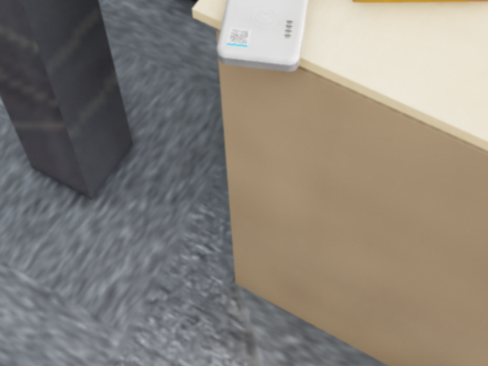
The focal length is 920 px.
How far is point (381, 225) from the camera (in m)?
1.17
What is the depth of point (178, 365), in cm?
156.1
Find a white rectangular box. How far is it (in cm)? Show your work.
Location: (256, 26)
Edges: (223, 12), (305, 24)
Size in the image = √((305 − 223)² + (24 − 12)²) = 83 px
Physical size ≈ 8.7 cm
Depth = focal length × physical size ÷ size in the image = 920 × 8.7 ÷ 83 = 96.4 cm
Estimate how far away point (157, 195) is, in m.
1.73
